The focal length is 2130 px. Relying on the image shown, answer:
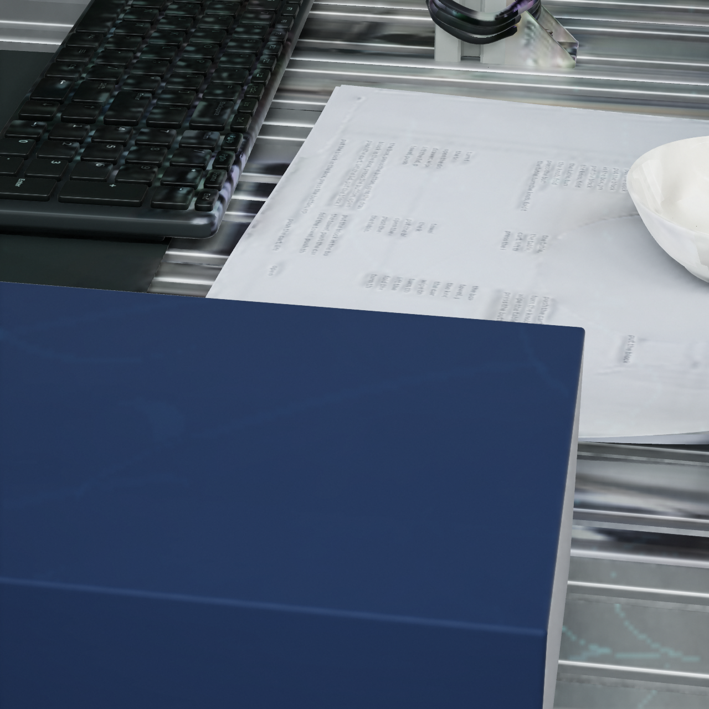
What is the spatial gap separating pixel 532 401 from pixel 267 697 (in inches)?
4.74

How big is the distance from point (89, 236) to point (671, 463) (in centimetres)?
26.9

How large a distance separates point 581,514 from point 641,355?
10.2 cm

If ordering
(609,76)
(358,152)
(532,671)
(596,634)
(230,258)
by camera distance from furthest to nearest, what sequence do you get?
1. (609,76)
2. (358,152)
3. (230,258)
4. (596,634)
5. (532,671)

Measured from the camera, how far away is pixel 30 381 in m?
0.591

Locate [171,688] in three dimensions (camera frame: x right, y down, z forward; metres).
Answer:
(-0.044, 0.081, 0.517)

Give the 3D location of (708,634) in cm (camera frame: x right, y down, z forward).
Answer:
(10.6, 8.4, 63.4)

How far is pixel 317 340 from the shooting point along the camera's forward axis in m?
0.612

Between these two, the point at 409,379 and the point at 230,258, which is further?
the point at 230,258

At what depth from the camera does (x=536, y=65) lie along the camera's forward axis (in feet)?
3.377

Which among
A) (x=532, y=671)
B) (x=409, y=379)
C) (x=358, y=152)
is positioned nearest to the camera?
(x=532, y=671)

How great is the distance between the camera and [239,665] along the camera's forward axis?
20.10 inches

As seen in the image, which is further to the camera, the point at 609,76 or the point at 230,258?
the point at 609,76

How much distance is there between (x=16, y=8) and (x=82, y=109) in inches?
7.35

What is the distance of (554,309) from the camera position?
0.806 m

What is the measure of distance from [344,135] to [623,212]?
0.139 m

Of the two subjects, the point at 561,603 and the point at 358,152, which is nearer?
the point at 561,603

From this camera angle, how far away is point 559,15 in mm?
1093

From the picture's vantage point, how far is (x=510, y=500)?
540 millimetres

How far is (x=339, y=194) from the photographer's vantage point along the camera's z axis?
893mm

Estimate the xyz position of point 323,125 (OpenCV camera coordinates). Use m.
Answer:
(-0.014, -0.103, 0.956)

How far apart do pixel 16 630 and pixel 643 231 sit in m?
0.420

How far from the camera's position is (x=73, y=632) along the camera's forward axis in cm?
51.3
